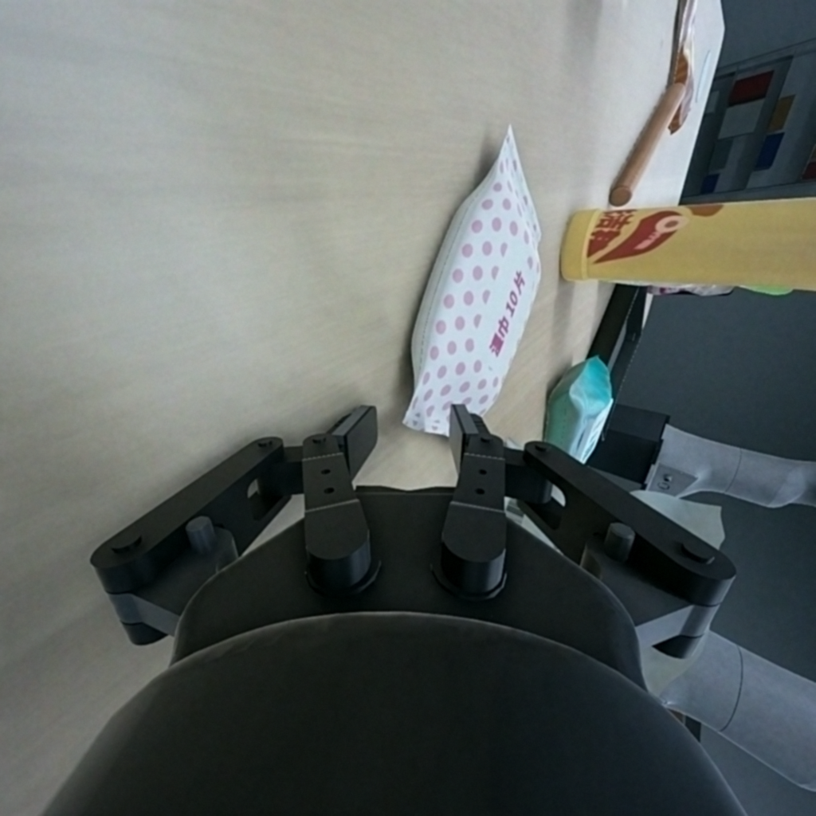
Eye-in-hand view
Projected onto the approach axis, the distance from the fingertips to the yellow bottle comes to fifteen centimetres.
The gripper's vertical error to the yellow bottle, expressed in its own frame, is eleven centimetres up.
The alignment correction needed for the teal wet wipes pack located at [575, 437] in the gripper's own frame is twenty-one centimetres to the right and twelve centimetres down.
Along the gripper's pointing direction, the teal wet wipes pack located at [575, 437] lies ahead of the fingertips by twenty-two centimetres.
With respect to the gripper tips, the lateral displacement of the yellow bottle is twenty-one centimetres to the right.
The lateral move that lines the hand up with pixel [806, 265] is twenty-eight centimetres to the right.
The fingertips would draw even with pixel [618, 91] after a forward move of twenty-six centimetres.
